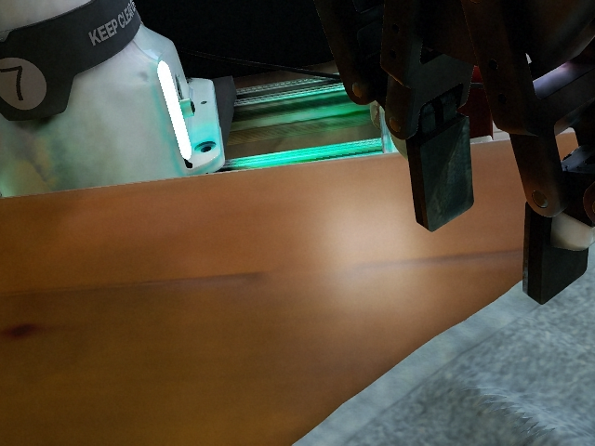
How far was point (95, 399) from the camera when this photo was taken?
0.265 meters

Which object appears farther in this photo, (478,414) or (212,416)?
(212,416)

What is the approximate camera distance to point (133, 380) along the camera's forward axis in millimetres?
268

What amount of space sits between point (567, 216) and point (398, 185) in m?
0.148

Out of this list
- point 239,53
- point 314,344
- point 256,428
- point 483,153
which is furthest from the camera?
point 239,53

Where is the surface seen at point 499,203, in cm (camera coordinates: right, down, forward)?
(8.8, -0.9, 31.0)

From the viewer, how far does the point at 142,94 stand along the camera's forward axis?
0.469m

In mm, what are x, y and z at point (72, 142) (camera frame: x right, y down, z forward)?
(-145, -52, 456)

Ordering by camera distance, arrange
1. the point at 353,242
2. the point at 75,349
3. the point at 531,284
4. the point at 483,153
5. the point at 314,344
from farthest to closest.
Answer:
the point at 483,153 > the point at 353,242 > the point at 75,349 > the point at 314,344 > the point at 531,284

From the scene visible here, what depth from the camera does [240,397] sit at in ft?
0.826

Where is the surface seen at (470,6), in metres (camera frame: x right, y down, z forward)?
(0.040, -0.050, 0.165)

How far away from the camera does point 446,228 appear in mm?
303

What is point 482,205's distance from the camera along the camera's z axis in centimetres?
31.0

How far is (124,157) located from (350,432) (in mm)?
303

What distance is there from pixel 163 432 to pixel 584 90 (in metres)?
0.173

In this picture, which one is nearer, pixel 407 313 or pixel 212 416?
pixel 212 416

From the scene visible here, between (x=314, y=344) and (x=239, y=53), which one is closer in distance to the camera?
(x=314, y=344)

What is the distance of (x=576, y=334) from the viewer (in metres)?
0.241

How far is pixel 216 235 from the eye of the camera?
33.1 cm

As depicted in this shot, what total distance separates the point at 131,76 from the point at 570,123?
336 millimetres

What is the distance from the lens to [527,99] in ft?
0.551

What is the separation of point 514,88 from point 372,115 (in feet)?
1.386

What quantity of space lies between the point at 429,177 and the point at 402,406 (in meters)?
0.075
